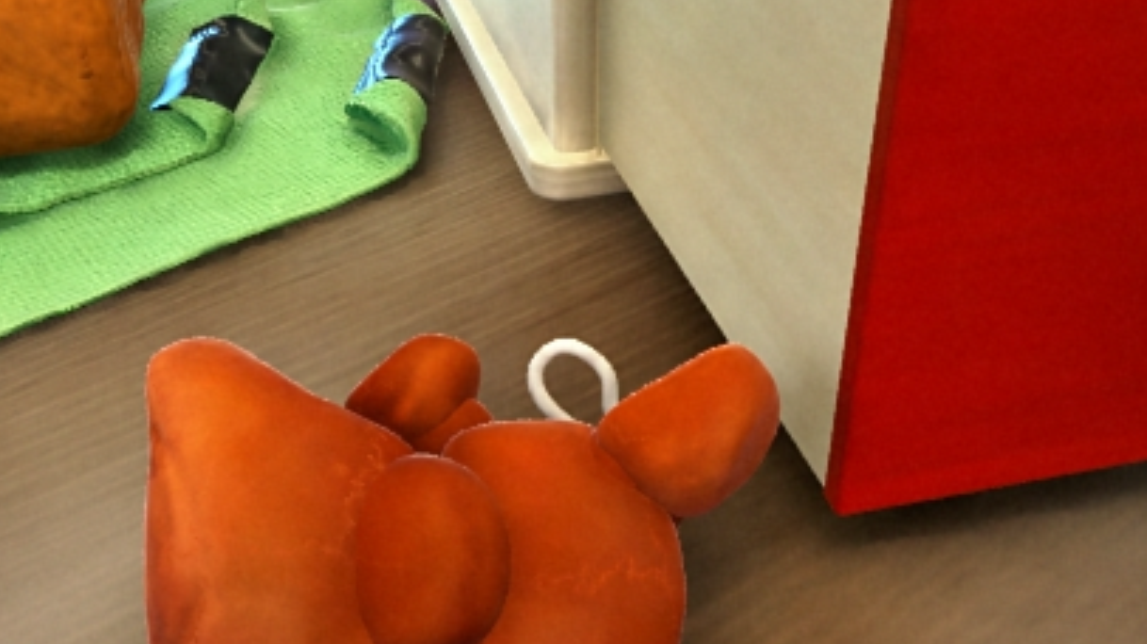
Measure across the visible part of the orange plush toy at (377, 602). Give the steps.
Physical span ≈ 5.9 cm
Opposite edges: (144, 594), (686, 614)
Span in the image = √((686 - 144)² + (614 - 594)²) = 542 px
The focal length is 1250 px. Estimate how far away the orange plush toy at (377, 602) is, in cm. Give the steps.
Distance = focal length · physical span / span in the image = 1250 · 5.9 / 542 = 13.6 cm
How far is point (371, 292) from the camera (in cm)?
23.6
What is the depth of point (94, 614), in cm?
17.2
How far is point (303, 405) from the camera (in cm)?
14.3
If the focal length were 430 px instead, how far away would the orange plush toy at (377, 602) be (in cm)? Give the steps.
Distance = focal length · physical span / span in the image = 430 · 5.9 / 542 = 4.7 cm
